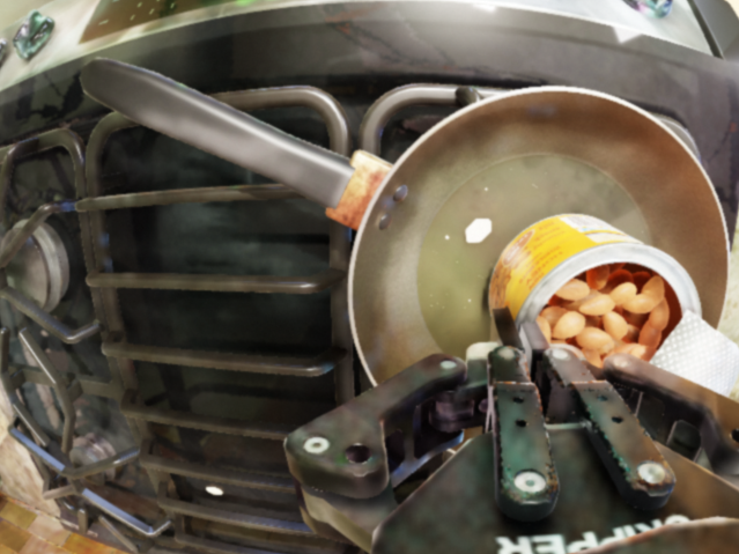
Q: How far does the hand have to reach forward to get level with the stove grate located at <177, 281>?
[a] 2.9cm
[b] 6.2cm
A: [b] 6.2cm
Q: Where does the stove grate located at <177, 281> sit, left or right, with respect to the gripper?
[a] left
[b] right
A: [a] left
